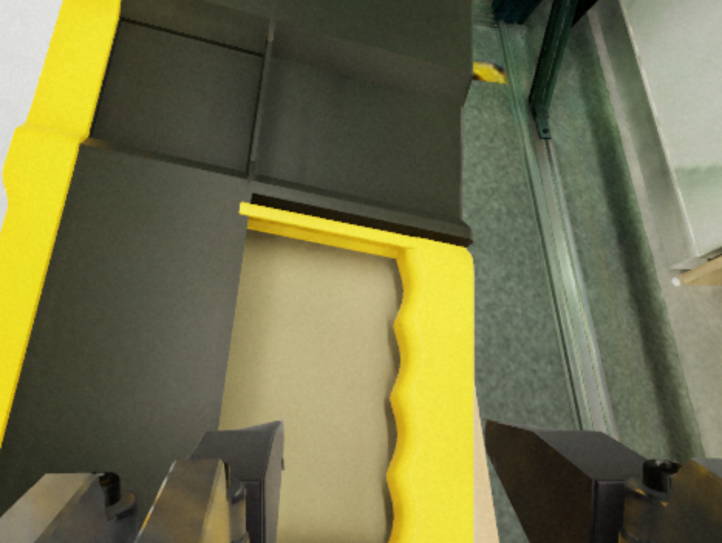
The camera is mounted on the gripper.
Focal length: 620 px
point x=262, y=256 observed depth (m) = 0.21
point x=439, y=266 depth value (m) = 0.22
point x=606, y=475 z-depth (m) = 0.09
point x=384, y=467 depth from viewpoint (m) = 0.20
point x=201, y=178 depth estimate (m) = 0.20
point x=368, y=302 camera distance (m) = 0.22
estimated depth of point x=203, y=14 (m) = 0.22
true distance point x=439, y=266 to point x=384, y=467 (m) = 0.07
